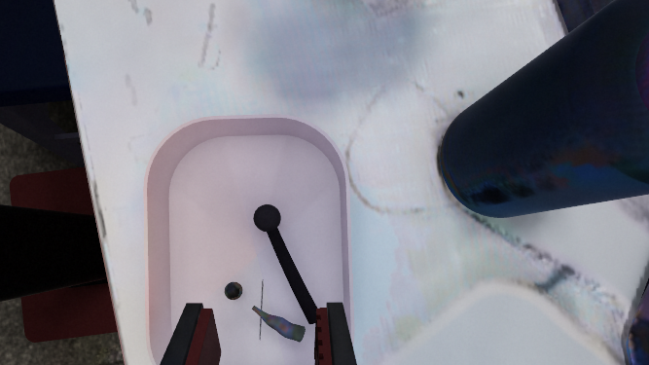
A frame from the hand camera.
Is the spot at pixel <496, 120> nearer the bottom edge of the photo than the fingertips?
No.
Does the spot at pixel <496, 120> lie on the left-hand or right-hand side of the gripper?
Going by the photo, right.
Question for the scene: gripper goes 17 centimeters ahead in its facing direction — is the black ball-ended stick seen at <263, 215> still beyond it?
No.
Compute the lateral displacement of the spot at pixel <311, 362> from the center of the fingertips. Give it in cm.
Something like 1.7 centimeters right.
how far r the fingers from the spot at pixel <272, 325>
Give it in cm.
About 7.9 centimeters from the spot at pixel <272, 325>.
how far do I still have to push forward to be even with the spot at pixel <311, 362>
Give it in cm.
It's 4.3 centimeters.
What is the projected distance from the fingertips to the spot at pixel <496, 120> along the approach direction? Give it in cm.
6.9 centimeters more.
